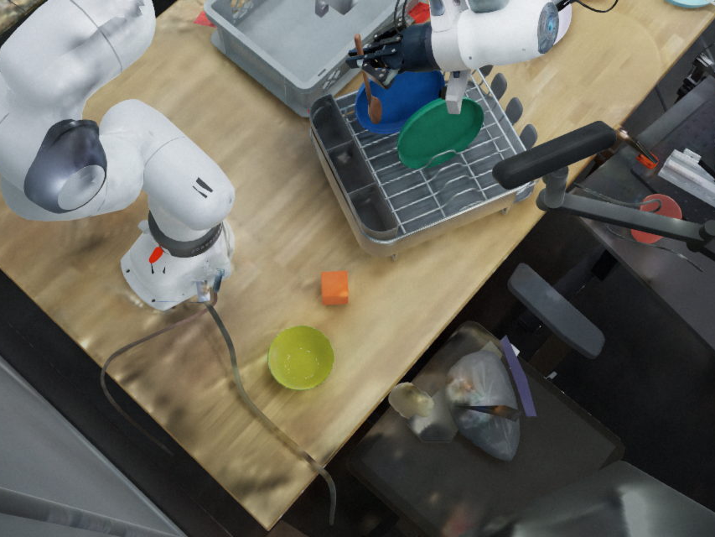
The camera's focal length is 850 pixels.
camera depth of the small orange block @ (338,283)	1.59 m
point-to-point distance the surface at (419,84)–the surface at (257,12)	0.45 m
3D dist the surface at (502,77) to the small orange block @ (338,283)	0.52 m
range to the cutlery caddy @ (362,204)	1.61 m
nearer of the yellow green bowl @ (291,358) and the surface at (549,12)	the surface at (549,12)
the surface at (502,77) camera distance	1.65 m
